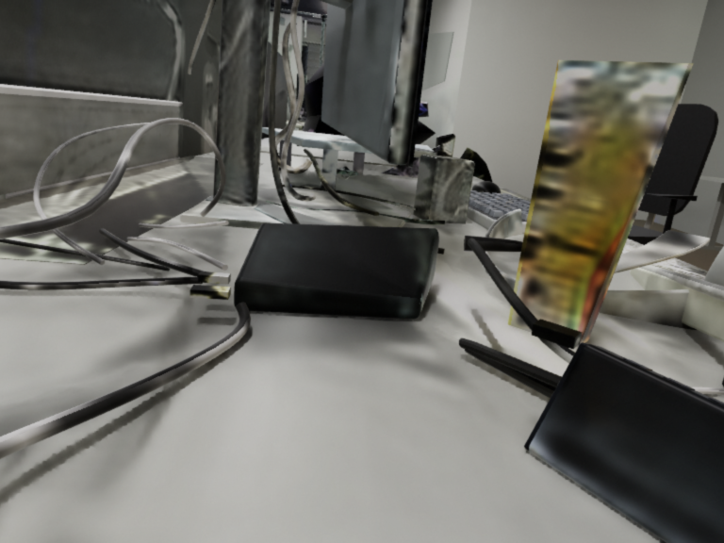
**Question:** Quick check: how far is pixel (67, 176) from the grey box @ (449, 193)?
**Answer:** 50.2cm

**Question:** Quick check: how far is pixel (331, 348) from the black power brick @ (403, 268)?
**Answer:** 9.3cm

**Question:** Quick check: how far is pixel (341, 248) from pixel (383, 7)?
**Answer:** 21.1cm

